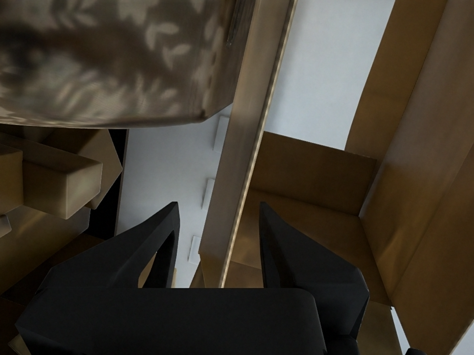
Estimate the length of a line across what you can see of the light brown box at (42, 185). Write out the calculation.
Real span ~ 10.3 cm
Edge pixels: (35, 209), (54, 147)
Span in pixels = sqrt((54 - 35)**2 + (209 - 147)**2) = 65 px
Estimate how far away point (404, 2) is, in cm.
47.6
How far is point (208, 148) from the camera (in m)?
0.814
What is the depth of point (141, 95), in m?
0.253
